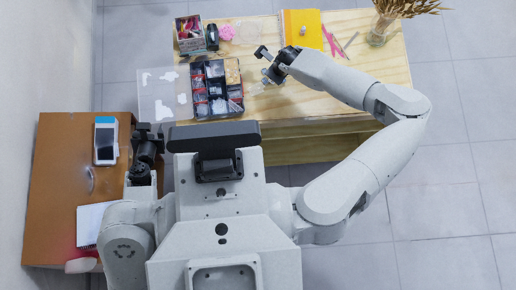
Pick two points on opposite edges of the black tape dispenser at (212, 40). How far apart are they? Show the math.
Actual size ~ 10.6 cm
Opposite edges: (211, 23), (214, 51)
Size in pixels = sqrt((214 - 211)**2 + (51 - 23)**2) = 28 px
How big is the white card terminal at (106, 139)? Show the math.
Actual size ~ 18.9 cm
Opposite edges: (106, 165), (107, 116)
Size in pixels = sqrt((107 - 106)**2 + (165 - 116)**2) = 49 px
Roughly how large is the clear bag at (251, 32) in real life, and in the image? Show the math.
Actual size ~ 9.6 cm
Opposite edges: (235, 32), (260, 32)
Size in pixels = 260 - 235 = 25 px
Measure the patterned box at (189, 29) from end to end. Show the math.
Actual size ~ 13.7 cm
Opposite edges: (187, 15), (193, 52)
Size in pixels = sqrt((193 - 187)**2 + (52 - 15)**2) = 37 px
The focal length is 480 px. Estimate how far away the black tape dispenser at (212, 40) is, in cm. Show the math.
Depth = focal length * actual size / size in pixels = 480 * 10.6 / 28 = 181.7 cm
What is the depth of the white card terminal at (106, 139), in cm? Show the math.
Depth = focal length * actual size / size in pixels = 480 * 18.9 / 49 = 185.1 cm
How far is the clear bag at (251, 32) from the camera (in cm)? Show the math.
Depth = focal length * actual size / size in pixels = 480 * 9.6 / 25 = 184.3 cm
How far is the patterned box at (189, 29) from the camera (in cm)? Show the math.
Depth = focal length * actual size / size in pixels = 480 * 13.7 / 37 = 177.7 cm
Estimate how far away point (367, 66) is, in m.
1.82
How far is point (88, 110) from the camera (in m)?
2.67
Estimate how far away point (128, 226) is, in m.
0.99
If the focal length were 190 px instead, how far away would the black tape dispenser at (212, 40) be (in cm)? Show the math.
Depth = focal length * actual size / size in pixels = 190 * 10.6 / 28 = 71.9 cm
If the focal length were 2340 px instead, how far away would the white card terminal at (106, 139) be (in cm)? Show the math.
Depth = focal length * actual size / size in pixels = 2340 * 18.9 / 49 = 902.6 cm
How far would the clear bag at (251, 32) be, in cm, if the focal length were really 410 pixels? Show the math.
Depth = focal length * actual size / size in pixels = 410 * 9.6 / 25 = 157.4 cm
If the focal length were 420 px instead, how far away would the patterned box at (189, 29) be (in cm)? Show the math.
Depth = focal length * actual size / size in pixels = 420 * 13.7 / 37 = 155.5 cm
